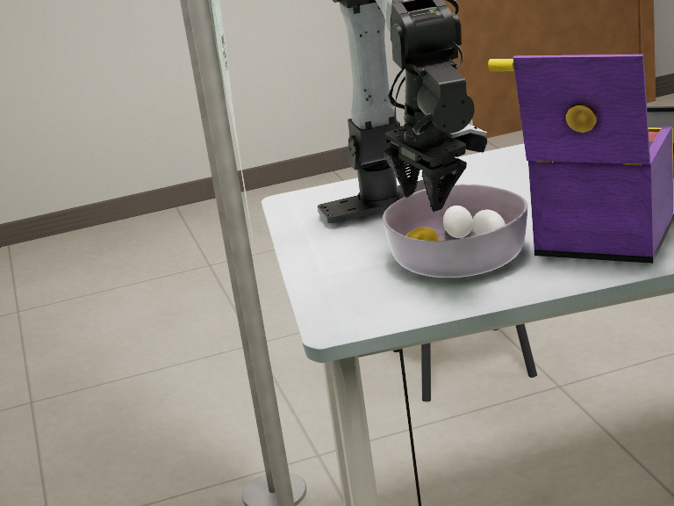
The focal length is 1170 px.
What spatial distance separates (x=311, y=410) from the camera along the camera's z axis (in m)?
2.798

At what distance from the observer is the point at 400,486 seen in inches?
97.25

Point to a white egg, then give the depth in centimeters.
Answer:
[461,216], 173.2 centimeters

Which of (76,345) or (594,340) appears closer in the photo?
(594,340)

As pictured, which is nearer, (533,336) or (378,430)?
(378,430)

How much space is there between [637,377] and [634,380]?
18 millimetres

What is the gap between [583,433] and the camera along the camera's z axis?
2.563 metres

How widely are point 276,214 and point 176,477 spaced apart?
90.1 cm

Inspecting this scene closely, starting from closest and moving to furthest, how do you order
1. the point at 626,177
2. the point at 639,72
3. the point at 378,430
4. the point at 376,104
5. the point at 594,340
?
the point at 639,72 < the point at 626,177 < the point at 376,104 < the point at 378,430 < the point at 594,340

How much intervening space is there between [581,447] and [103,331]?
1467 mm

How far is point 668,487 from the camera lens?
234.7cm

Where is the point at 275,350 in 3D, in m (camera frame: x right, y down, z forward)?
(-0.165, 0.258, 3.106)

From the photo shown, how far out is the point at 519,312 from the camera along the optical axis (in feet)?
5.063

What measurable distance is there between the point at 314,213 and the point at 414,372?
1053 mm

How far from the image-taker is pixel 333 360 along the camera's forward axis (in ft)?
5.197

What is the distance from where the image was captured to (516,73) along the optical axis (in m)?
1.541

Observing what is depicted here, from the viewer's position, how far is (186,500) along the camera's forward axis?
2.524 m

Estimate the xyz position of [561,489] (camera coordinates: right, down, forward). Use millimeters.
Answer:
(459, 484, 2387)

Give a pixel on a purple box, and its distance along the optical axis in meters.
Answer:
(621, 214), 1.594 meters
